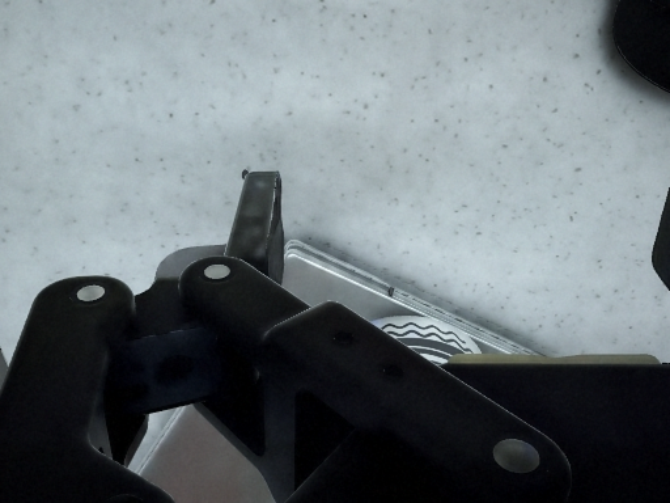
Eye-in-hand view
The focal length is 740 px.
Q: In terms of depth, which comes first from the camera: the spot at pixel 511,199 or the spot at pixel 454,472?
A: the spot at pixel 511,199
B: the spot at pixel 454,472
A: B
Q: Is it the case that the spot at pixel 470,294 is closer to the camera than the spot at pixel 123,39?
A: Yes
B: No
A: B
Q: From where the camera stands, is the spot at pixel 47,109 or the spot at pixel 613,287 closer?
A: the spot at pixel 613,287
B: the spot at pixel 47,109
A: B
